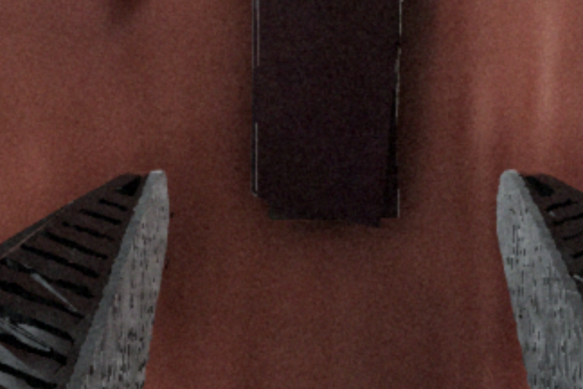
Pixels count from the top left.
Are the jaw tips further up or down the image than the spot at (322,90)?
down

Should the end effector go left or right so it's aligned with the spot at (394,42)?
right

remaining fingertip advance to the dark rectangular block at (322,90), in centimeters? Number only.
2.5

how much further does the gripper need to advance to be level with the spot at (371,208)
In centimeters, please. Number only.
1.6

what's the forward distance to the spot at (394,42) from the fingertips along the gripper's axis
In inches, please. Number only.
1.1

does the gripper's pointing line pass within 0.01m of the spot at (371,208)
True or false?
false

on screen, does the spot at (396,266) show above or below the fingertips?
below

